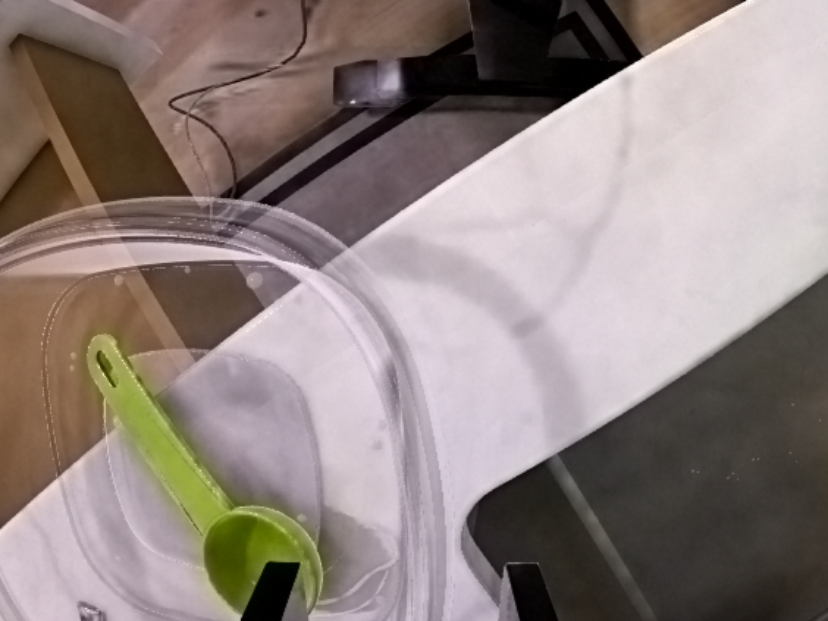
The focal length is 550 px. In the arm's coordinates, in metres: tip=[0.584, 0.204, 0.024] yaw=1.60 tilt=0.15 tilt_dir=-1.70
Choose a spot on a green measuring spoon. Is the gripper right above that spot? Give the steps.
Green measuring spoon: pixel (175, 463)
Where the gripper would land: (412, 562)
Error right in the image ≈ -0.081 m
Error up in the image ≈ 0.003 m
Image right, in the arm's axes = (cos(yaw), sin(yaw)) = (cos(1.60), sin(1.60)) = (-0.029, 1.000)
Image up, in the arm's axes = (-sin(yaw), cos(yaw)) = (-1.000, -0.029)
Move = error right × image right + error up × image up = -0.081 × (-0.029, 1.000) + 0.003 × (-1.000, -0.029) = (-0.001, -0.081) m
Target = tip + move = (0.584, 0.204) + (-0.001, -0.081) = (0.583, 0.123) m
Length of the move = √((-0.001)² + (-0.081)²) = 0.081 m
Lined up (within 0.02 m)? 0.081 ≥ 0.02, so no
